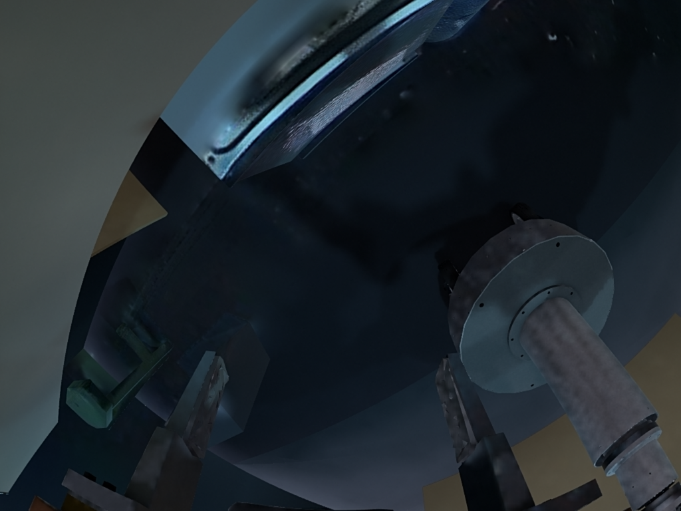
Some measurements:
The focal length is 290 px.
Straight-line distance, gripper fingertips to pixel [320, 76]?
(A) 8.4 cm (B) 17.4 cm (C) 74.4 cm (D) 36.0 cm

D

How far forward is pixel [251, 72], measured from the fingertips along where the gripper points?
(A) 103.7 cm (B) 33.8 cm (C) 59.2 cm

B

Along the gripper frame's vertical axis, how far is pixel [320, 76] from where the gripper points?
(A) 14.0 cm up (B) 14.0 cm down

A

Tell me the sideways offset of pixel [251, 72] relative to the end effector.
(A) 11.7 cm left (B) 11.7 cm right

A

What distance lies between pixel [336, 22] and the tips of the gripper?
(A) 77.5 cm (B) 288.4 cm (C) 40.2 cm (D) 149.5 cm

C

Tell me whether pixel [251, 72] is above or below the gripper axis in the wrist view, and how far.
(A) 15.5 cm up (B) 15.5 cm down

A

